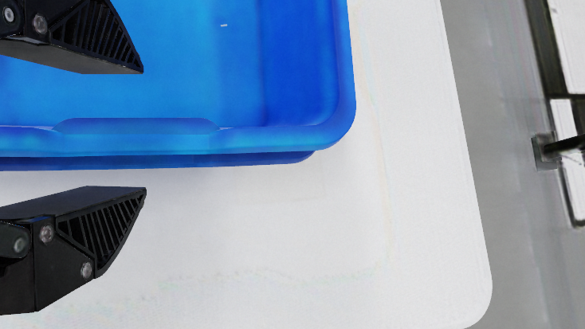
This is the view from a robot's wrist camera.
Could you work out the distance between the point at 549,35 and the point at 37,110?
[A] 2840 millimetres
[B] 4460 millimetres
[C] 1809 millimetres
C
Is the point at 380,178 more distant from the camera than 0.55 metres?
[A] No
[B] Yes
A
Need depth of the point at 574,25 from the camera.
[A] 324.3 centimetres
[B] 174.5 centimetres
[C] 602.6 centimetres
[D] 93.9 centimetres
B
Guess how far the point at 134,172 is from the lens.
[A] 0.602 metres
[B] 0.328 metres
B
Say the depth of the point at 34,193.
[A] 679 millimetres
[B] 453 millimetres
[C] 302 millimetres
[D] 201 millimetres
C
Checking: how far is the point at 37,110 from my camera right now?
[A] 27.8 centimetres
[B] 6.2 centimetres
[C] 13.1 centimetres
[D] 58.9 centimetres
A
